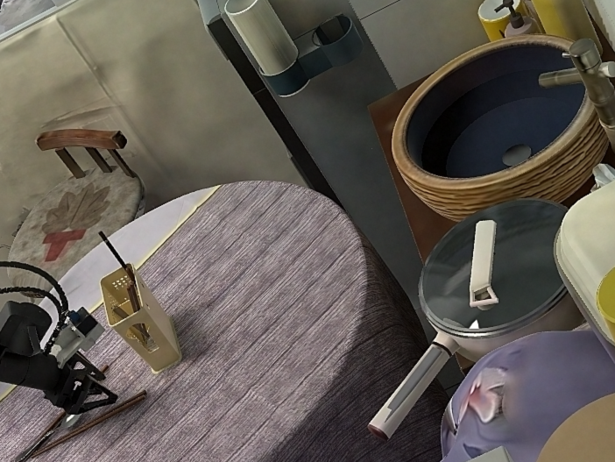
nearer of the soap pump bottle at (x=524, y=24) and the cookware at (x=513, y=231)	the cookware
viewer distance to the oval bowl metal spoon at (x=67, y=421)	2.78 m
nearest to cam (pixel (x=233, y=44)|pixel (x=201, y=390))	pixel (x=201, y=390)
